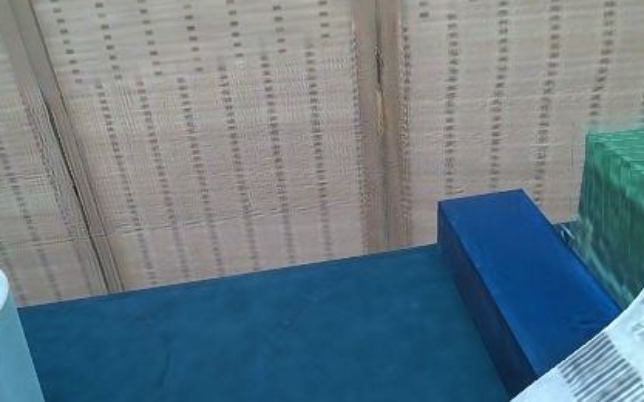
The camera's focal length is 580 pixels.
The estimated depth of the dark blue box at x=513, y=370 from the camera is 267 millimetres.
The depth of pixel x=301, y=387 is 297 millimetres.
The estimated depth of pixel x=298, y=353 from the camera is 319 millimetres.
